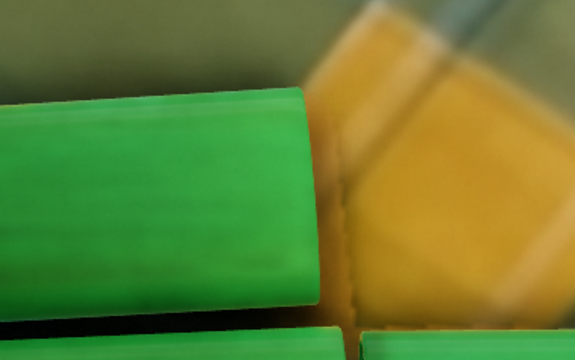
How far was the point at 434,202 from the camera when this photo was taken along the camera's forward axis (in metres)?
0.513

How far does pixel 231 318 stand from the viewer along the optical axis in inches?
19.87

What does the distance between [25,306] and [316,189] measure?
46 mm

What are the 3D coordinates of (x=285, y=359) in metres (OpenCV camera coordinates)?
(0.000, 0.023, 0.484)

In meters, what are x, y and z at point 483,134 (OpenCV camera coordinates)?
(0.026, -0.006, 0.518)

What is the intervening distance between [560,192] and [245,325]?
4.7cm

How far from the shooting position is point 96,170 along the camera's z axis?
1.619ft

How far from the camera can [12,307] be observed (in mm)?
492

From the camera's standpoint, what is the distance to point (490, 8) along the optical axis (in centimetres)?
52.7

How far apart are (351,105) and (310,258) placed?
3.4 centimetres

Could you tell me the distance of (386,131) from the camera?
518mm

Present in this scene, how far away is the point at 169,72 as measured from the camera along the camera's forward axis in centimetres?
52.1

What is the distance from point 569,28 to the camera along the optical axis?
0.526 meters

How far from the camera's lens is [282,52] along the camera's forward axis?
1.715 ft

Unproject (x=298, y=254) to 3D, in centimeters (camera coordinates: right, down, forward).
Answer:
(0.1, 1.0, 49.2)

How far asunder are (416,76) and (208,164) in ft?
0.133

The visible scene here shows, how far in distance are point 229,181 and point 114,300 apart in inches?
0.84

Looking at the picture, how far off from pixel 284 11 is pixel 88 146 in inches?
1.72
